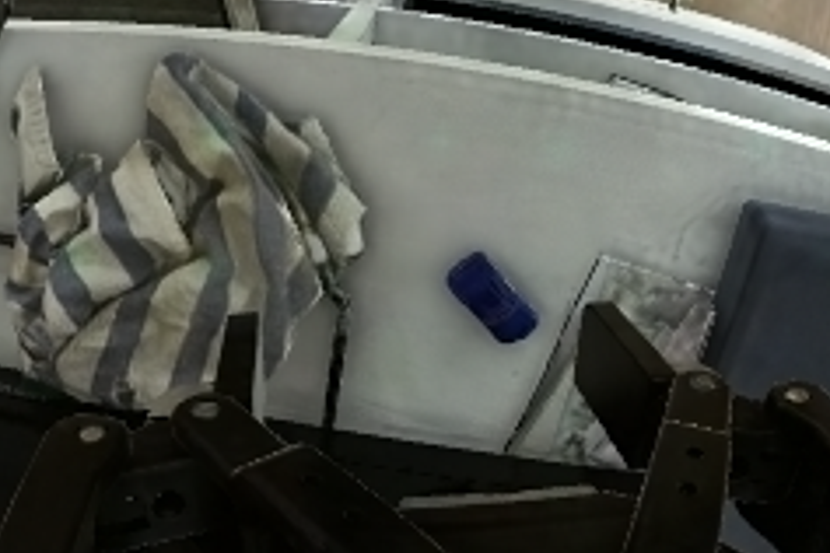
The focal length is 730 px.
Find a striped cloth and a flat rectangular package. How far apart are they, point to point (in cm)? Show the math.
Striped cloth: at (134, 285), depth ≈ 44.2 cm
Flat rectangular package: at (632, 278), depth ≈ 44.4 cm
Difference in the image plane ≈ 31.8 cm
Depth difference = 44.4 - 44.2 = 0.2 cm
Total distance = √(difference in the image plane² + depth difference²) = √(31.8² + 0.2²) = 31.8 cm
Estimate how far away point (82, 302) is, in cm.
44.0
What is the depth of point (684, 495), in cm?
8.5
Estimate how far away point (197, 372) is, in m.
0.461
